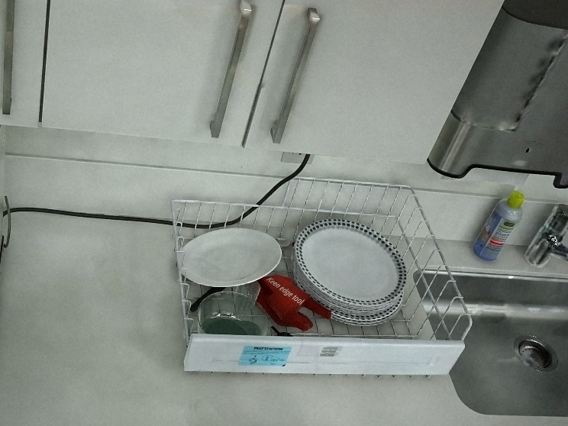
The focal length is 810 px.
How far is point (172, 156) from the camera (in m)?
1.81
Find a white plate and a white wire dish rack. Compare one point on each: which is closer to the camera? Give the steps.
White plate: pixel (371, 264), depth ~ 186.0 cm
White wire dish rack: pixel (347, 357), depth ~ 159.9 cm
Compare the depths: 159.9 < 186.0
Closer: white wire dish rack
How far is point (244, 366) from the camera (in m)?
1.58
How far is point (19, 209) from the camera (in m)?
1.83
